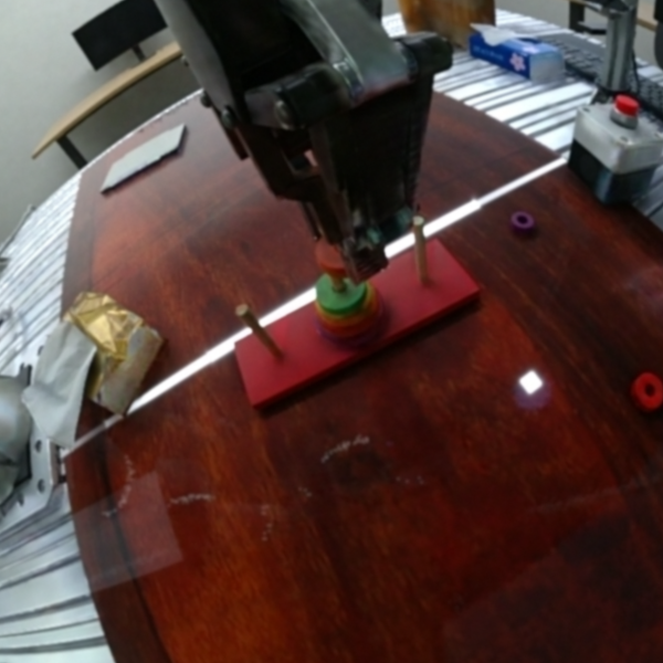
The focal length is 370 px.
From the lens, the blue tissue pack seen at column 532, row 55 is about 37 centimeters away.
Measured from the camera, the farther of the red small ring seen at column 651, row 380 and the plate seen at column 124, row 174 is the plate.
Comparing the spot at pixel column 494, row 585 with the spot at pixel column 466, row 311, the object at greater depth is the spot at pixel column 466, row 311.
The spot at pixel column 336, row 574 appears at a camera distance of 19 centimeters.
The z-distance from the camera to the spot at pixel column 304, row 209 is 17 centimeters.
The range from the camera to the spot at pixel column 43, row 260 is 51 centimeters.
